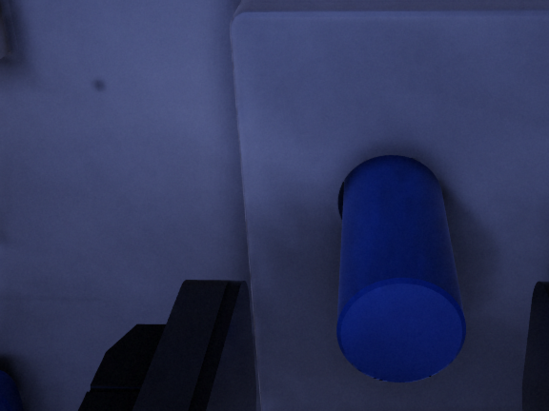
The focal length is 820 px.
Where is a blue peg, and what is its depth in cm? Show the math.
Location: (390, 289)
Opposite edges: (339, 268), (455, 268)
Size in the image = 455 − 339 = 116 px
Real size ≈ 1.5 cm
Distance = focal length × real size ÷ size in the image = 820 × 1.5 ÷ 116 = 10.6 cm
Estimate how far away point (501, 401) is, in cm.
15.2
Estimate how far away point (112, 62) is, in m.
0.14
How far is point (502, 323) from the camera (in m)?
0.14
